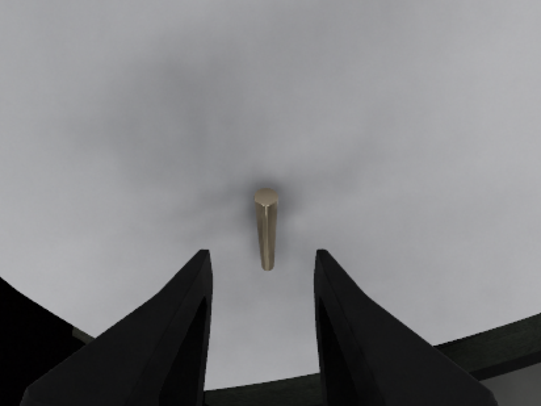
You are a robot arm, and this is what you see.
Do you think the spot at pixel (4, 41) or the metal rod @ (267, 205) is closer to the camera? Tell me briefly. Should be the spot at pixel (4, 41).
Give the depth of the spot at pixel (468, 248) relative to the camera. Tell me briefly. The spot at pixel (468, 248) sits about 15.5cm away.
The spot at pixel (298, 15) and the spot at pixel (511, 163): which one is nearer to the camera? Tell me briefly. It's the spot at pixel (298, 15).
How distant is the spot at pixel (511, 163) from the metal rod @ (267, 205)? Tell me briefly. Roughly 8.5cm.
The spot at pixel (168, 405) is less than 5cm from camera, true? no
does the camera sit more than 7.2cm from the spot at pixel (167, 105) yes
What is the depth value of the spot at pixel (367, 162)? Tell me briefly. The camera is 12.3cm from the spot at pixel (367, 162).
